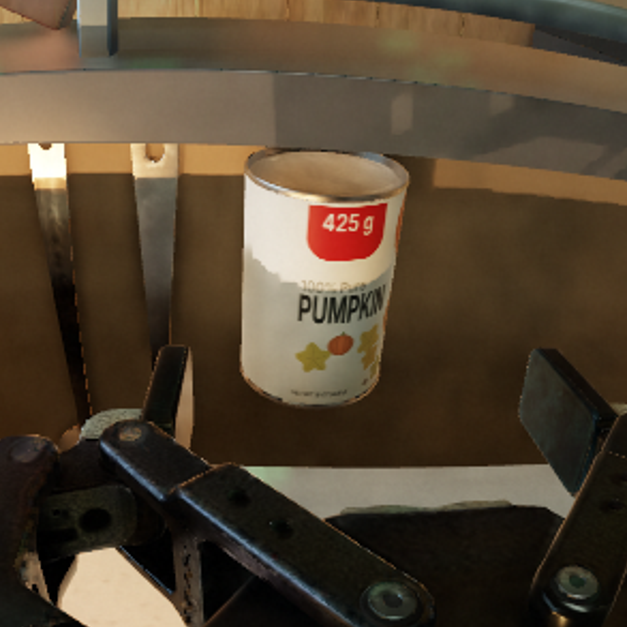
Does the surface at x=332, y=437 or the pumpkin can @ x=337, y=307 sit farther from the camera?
the surface at x=332, y=437

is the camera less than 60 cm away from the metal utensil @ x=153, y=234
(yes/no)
yes

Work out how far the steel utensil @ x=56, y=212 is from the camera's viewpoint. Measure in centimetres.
around 32.5 cm

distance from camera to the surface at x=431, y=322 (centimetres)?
around 38.3 cm

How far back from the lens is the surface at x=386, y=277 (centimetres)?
around 29.4 cm

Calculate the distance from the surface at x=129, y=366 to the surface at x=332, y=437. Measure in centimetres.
around 14.3 cm

